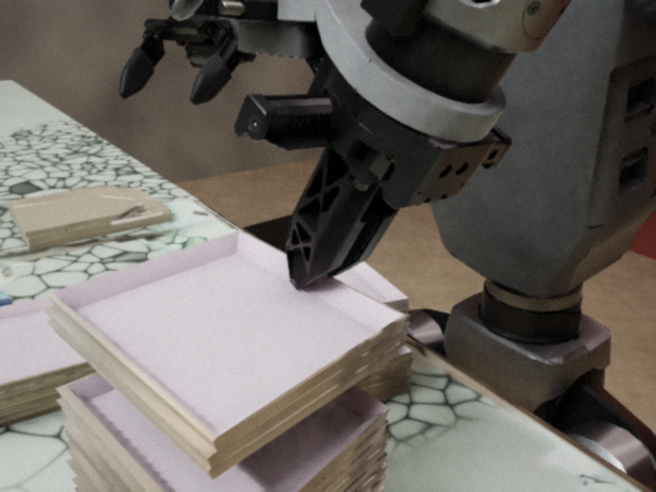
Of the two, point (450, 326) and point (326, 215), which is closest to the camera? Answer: That's point (326, 215).
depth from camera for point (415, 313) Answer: It's about 73.5 cm away.
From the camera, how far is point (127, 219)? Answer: Around 74.7 cm.
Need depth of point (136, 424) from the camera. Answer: It's roughly 28.3 cm from the lens.
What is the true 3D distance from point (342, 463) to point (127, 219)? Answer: My estimate is 54.2 cm.
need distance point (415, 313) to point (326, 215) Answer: My estimate is 49.3 cm.
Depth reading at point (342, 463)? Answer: Approximately 26.7 cm.
